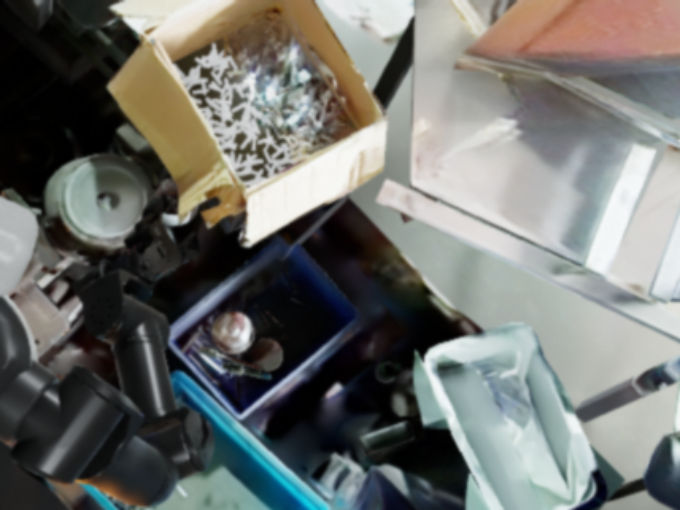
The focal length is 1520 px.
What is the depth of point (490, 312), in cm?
338.2
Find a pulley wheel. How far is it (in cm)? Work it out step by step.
Pixel: (126, 173)
Opposite edges: (76, 238), (127, 159)
Apparent size = sqrt((127 - 76)**2 + (238 - 159)**2) = 94 px
Physical size ~ 16.6 cm
Distance = focal length * physical size / apparent size = 1520 * 16.6 / 94 = 268.4 cm
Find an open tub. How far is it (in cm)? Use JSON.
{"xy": [501, 426], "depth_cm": 263.6}
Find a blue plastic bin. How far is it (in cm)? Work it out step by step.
Pixel: (310, 332)
Opposite edges: (200, 379), (323, 273)
Apparent size = sqrt((323 - 200)**2 + (379 - 273)**2) = 162 px
Physical size ~ 28.3 cm
Distance = focal length * physical size / apparent size = 1520 * 28.3 / 162 = 265.5 cm
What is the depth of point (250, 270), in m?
2.644
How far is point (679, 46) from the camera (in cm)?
258.5
